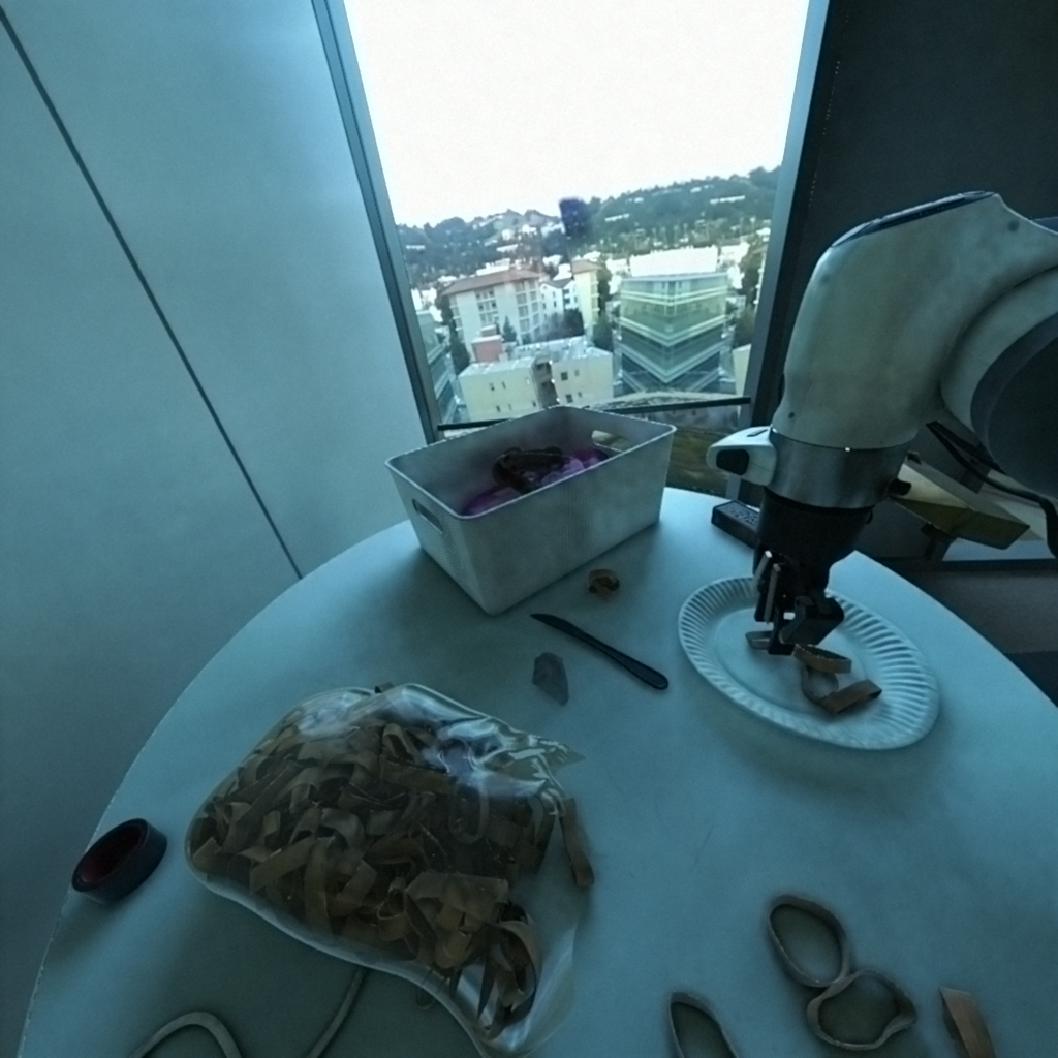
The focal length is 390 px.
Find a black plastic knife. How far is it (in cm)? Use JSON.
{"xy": [632, 667], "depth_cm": 42.1}
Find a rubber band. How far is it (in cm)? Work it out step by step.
Pixel: (794, 900)
Edges: (776, 954), (839, 922)
Span in pixels = √((839 - 776)² + (954 - 922)²) = 71 px
Physical span ≈ 4.4 cm
Depth = focal length × physical span / span in pixels = 390 × 4.4 / 71 = 24.2 cm
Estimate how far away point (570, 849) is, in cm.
27.5
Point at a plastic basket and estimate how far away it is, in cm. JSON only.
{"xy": [576, 515], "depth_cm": 52.8}
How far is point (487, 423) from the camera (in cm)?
189.4
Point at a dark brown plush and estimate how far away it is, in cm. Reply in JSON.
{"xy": [538, 460], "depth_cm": 62.3}
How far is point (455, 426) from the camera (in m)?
1.920
